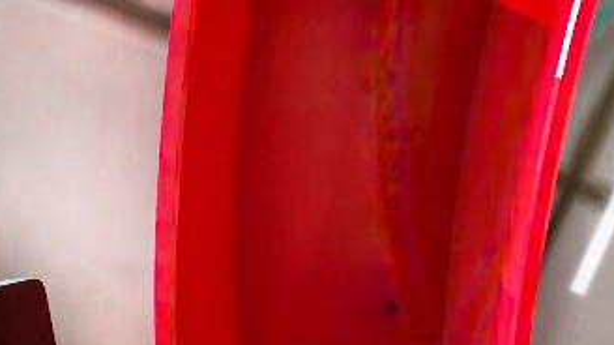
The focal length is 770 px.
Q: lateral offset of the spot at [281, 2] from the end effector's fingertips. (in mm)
left 12mm
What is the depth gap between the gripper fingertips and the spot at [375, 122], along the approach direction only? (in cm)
2.7cm
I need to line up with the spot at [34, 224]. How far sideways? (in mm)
left 49mm
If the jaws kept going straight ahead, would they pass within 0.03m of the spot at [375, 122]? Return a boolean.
true
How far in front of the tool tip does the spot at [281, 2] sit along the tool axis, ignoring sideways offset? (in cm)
3.0cm
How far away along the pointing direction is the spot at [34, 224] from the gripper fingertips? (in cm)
2.6cm
